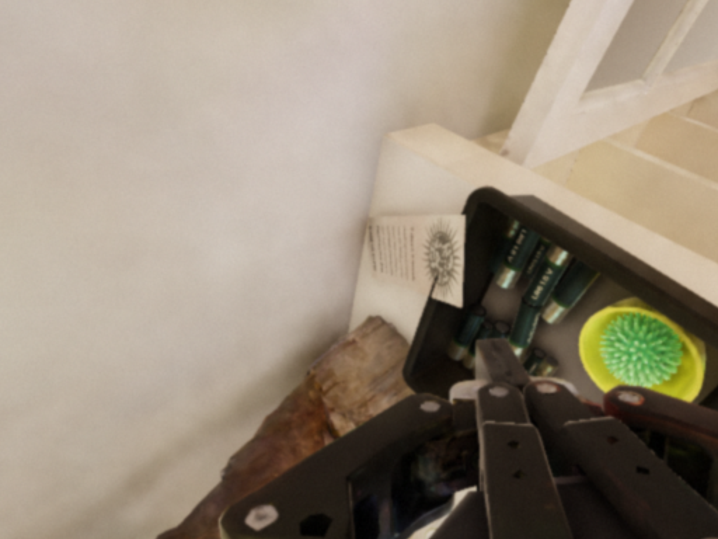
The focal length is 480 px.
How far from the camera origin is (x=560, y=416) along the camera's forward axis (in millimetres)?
105

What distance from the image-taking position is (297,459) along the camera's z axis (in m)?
0.385

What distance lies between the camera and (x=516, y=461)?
0.086 metres

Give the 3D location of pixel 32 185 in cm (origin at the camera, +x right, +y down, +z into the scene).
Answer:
(-13.7, -3.5, 22.0)

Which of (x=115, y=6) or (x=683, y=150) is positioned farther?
(x=683, y=150)

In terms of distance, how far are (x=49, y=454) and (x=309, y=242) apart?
20.5 centimetres

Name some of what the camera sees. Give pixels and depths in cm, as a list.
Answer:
- bookmark (393, 258): 36.5 cm
- battery (563, 299): 27.6 cm
- green spiky ball (635, 350): 23.1 cm

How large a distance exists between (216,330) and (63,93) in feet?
0.593

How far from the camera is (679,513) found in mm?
69

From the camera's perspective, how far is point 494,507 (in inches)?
2.97

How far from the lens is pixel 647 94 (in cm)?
53.4

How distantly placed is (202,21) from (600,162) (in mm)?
550

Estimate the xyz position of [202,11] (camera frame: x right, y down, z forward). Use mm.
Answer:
(-69, -117, 230)

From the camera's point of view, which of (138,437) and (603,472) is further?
(138,437)

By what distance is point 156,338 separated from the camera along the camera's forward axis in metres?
0.314

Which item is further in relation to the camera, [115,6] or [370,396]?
[370,396]

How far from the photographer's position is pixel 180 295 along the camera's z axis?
0.308 meters

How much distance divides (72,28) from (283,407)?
28.9 centimetres
